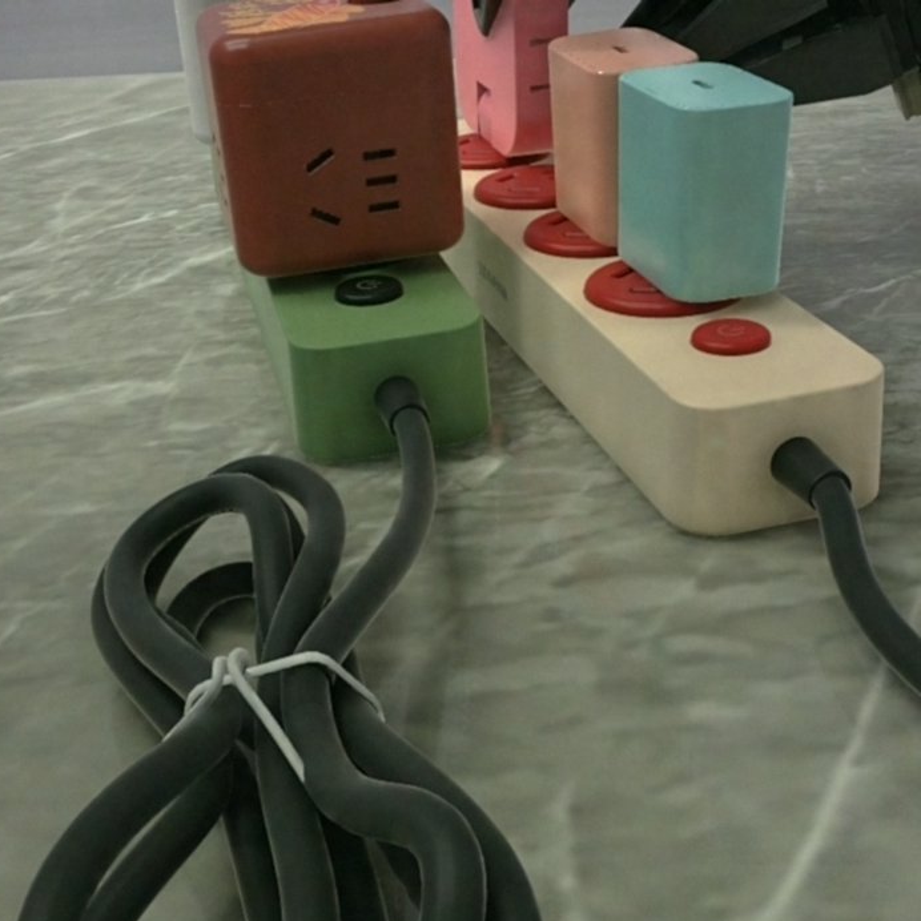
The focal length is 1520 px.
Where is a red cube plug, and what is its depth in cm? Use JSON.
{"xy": [309, 116], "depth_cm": 35.0}
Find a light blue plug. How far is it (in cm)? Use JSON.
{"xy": [687, 217], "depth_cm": 32.4}
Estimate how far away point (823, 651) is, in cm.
26.9
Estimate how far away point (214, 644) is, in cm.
28.6
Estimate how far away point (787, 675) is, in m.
0.26
